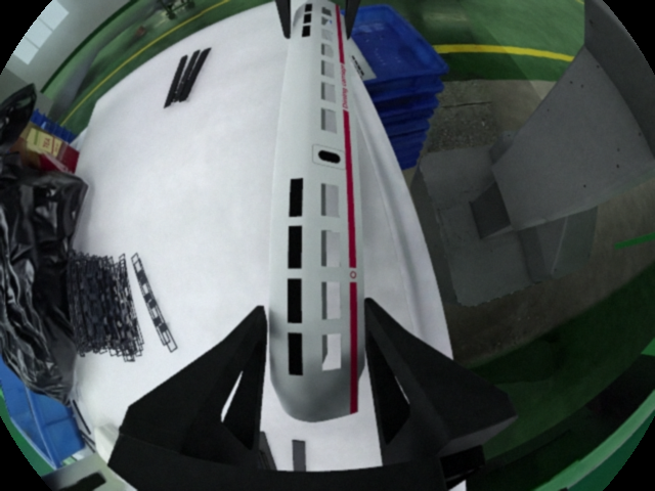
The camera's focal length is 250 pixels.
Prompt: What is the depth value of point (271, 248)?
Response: Approx. 11 cm

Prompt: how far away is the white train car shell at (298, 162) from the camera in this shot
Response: Approx. 11 cm

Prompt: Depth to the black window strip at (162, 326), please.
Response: Approx. 16 cm

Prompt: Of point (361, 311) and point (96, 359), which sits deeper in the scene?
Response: Point (96, 359)

